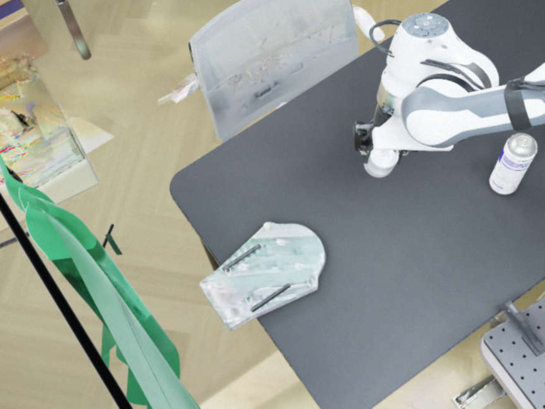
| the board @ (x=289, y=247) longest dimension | 0.28 meters. |
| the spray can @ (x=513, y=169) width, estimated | 0.06 meters. |
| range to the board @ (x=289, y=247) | 1.45 meters. |
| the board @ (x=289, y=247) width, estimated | 0.17 meters. |
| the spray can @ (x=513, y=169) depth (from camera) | 1.37 meters. |
